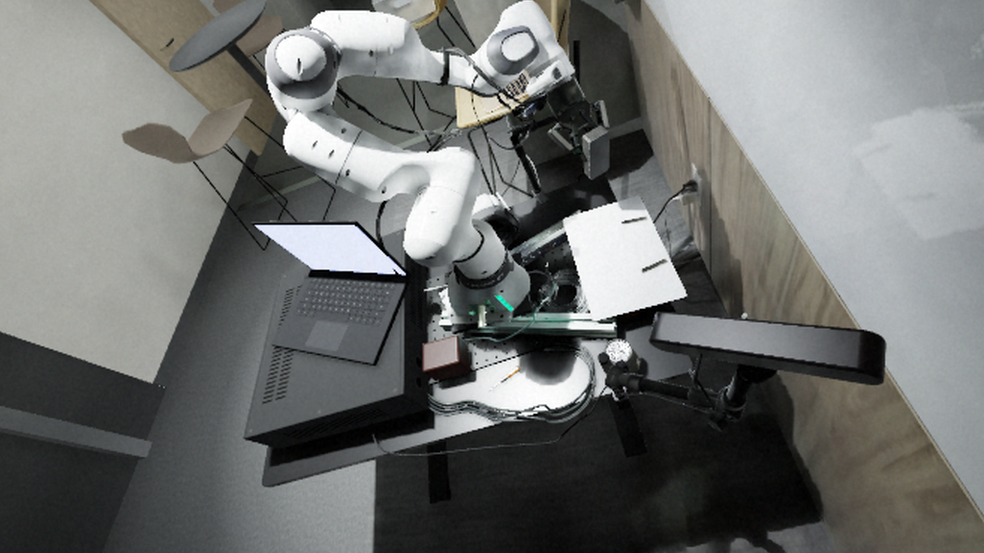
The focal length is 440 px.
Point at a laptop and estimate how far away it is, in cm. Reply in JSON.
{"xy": [357, 316], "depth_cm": 110.2}
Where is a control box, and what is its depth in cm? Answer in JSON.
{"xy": [291, 382], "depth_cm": 108.4}
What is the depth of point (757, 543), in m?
1.256
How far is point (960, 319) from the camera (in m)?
0.475
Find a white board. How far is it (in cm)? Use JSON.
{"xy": [632, 243], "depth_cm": 103.7}
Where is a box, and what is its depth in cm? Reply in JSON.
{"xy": [442, 352], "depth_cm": 103.0}
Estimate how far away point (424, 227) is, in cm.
76.3
